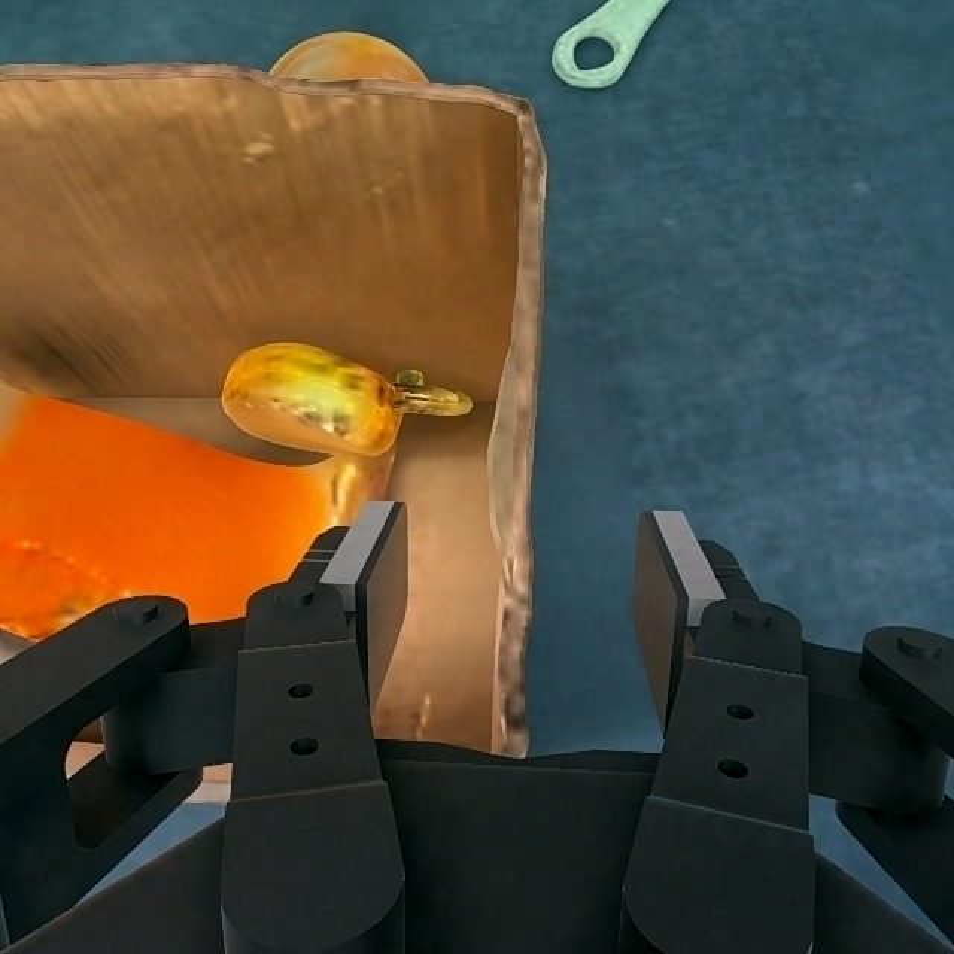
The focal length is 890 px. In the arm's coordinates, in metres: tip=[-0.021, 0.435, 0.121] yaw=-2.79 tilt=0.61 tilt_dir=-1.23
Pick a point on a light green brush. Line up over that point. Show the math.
Light green brush: at (620, 30)
Going straight down, the gripper lands at: (516, 624)
Offset right in the image: about 0.035 m
Offset up in the image: about 0.256 m
Image right, in the arm's axes = (cos(yaw), sin(yaw)) = (cos(-2.79), sin(-2.79)) = (-0.939, -0.344)
Image up, in the arm's axes = (-sin(yaw), cos(yaw)) = (0.344, -0.939)
Move = offset right * image right + offset up * image up = 0.035 * (-0.939, -0.344) + 0.256 * (0.344, -0.939) = (0.055, -0.252) m
Goal = tip + move = (-0.021, 0.435) + (0.055, -0.252) = (0.034, 0.183) m
Length of the move = sqrt(0.055^2 + (-0.252)^2) = 0.258 m
Lined up to begin with (within 0.02 m)? 0.258 >= 0.02, so no
